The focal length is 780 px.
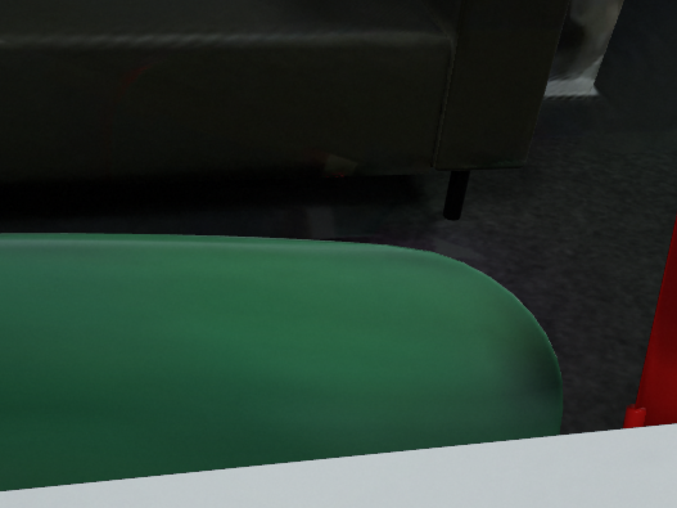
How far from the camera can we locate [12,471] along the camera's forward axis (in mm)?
256

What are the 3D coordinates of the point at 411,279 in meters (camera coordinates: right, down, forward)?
(0.021, 0.007, 0.224)

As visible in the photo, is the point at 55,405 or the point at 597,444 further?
the point at 55,405

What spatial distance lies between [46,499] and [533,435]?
0.14 metres

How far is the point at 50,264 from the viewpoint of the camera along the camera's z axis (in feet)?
0.73

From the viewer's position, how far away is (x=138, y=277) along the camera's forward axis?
0.742ft

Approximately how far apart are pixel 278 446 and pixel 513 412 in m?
0.08

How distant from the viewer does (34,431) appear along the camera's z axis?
9.84 inches

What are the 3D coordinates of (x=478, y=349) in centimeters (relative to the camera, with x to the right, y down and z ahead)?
(4.2, 2.8, 23.3)

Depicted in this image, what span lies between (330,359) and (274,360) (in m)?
0.02

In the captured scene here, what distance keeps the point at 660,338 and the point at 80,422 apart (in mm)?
277

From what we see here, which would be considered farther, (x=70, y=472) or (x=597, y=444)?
(x=70, y=472)

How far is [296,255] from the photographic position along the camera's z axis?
0.22 m

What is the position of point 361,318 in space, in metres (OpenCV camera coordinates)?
(0.007, 0.019, 0.230)

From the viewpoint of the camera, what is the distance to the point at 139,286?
0.747 ft

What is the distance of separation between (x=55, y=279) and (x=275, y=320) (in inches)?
2.53

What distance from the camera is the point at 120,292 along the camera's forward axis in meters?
0.23

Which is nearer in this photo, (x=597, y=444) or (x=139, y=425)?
(x=597, y=444)

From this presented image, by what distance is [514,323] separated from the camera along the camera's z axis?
0.23 meters

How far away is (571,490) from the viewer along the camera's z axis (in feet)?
0.67

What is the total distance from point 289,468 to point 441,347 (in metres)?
0.06
